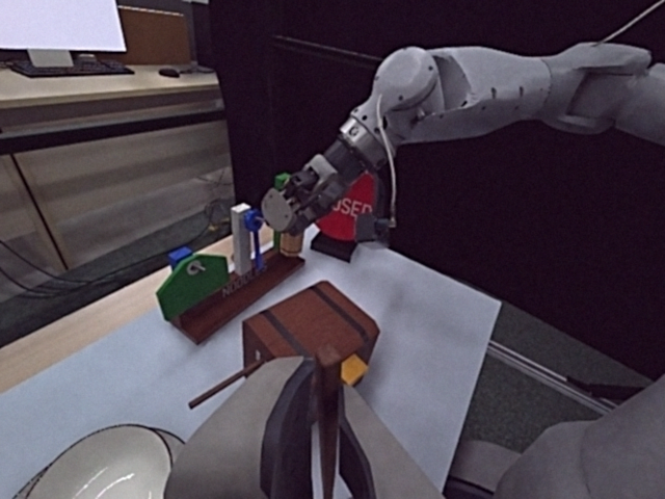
1. Does the green sign at 175,287 or the key at 253,213 sit farther from the camera?
key
2. Q: distance between the key at 253,213 and the green sign at 175,287 in centimeters? Just the number.
14.9
3. Of the point at 22,425 and the point at 27,337, which is a longer way from the camera?
point at 27,337
4. Could you figure out which of the point at 340,274 and the point at 609,479 is farther away?
point at 340,274
